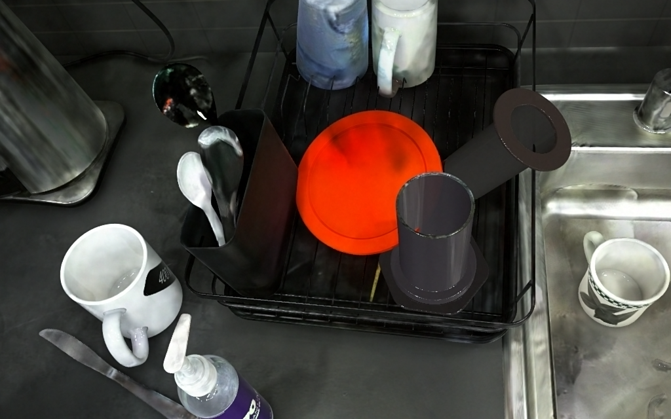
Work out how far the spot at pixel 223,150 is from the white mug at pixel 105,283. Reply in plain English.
Close to 24.4 centimeters.
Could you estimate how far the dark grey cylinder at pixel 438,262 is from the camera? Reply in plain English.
The dark grey cylinder at pixel 438,262 sits about 50.9 centimeters away.
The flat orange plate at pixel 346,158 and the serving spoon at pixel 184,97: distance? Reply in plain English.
Close to 17.9 centimeters.
